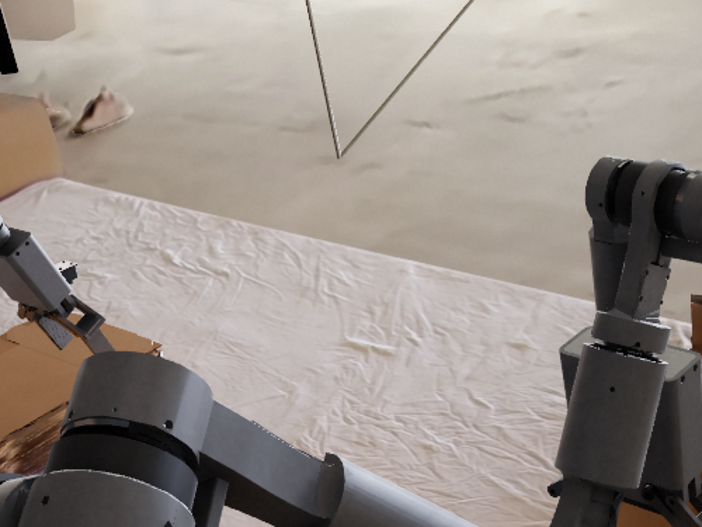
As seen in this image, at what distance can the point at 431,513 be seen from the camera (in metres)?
0.872

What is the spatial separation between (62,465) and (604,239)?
0.432m

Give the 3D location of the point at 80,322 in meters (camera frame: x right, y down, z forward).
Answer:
(-0.326, 0.071, 1.814)

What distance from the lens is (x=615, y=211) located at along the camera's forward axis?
995 millimetres

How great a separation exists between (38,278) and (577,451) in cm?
94.7

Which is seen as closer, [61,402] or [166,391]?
[166,391]

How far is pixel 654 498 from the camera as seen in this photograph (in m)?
1.093

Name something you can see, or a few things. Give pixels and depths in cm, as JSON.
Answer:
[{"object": "flat cartons", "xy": [16, 434], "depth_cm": 180.9}]

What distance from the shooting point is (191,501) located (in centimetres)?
77.1

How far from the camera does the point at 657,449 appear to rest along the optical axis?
1.064 meters

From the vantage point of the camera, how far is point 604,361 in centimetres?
97.4

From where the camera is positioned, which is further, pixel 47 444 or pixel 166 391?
pixel 47 444

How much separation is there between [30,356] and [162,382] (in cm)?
125.7

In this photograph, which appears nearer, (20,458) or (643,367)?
(643,367)

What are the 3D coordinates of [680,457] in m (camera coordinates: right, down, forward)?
(0.232, 0.137, 1.060)

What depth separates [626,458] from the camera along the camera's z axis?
3.195ft

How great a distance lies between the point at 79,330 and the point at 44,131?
1055 millimetres

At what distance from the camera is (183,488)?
759 millimetres
